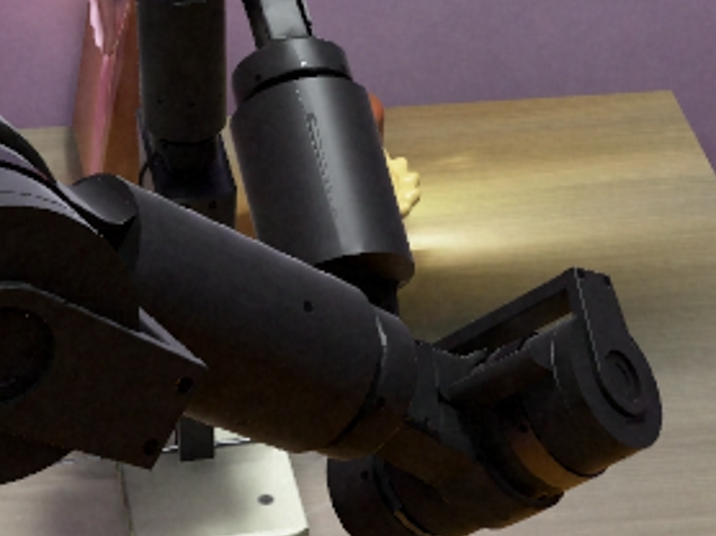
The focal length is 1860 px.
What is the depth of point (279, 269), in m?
0.706
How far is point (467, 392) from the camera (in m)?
0.789
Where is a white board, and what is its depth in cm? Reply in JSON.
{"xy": [227, 501], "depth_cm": 118.3}
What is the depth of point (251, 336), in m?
0.688
